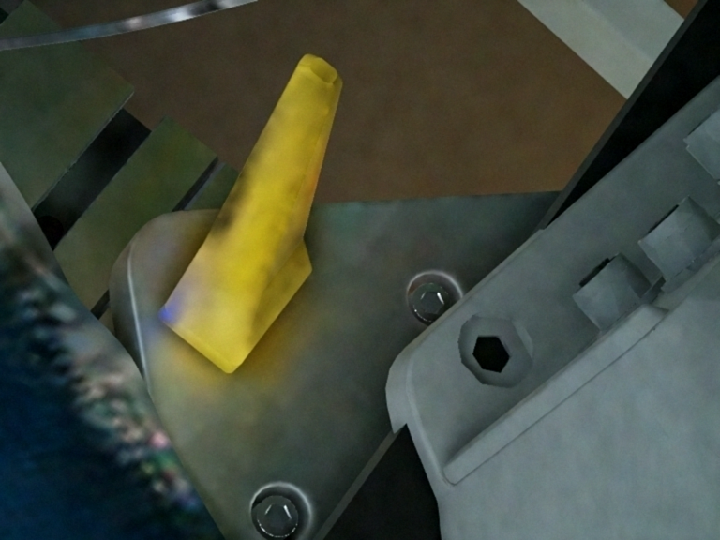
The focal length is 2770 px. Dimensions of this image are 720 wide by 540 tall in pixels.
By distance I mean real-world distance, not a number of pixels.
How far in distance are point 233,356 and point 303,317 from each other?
22 millimetres

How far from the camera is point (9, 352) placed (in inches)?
22.73

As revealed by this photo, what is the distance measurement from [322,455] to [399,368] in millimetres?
31

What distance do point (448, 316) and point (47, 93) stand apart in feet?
0.347

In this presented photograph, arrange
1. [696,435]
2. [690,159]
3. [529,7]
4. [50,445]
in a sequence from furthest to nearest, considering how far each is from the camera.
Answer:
[529,7]
[690,159]
[50,445]
[696,435]

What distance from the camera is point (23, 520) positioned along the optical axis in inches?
21.94

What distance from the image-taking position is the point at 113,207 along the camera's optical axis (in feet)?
1.965

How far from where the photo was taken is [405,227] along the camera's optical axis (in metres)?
0.605

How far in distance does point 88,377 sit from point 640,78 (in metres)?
0.856

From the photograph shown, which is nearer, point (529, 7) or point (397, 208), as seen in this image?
point (397, 208)

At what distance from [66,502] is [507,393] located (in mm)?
92

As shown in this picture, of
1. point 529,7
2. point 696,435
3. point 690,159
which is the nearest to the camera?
point 696,435

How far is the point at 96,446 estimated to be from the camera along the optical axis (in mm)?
561

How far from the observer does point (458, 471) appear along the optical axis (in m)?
0.545

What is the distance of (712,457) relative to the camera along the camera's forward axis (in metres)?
0.475

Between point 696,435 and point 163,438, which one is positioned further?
point 163,438

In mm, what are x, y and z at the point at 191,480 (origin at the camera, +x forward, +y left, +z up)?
(566, 34, -43)

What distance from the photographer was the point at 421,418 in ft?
1.815

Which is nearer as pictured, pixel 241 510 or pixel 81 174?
pixel 241 510

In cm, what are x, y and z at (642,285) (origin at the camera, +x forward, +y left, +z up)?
(54.8, -5.6, -0.3)

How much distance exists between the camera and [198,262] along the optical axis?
57.6cm

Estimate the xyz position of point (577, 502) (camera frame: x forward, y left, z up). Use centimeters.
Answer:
(50.8, -4.0, -4.3)

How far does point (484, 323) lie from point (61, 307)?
0.295 ft
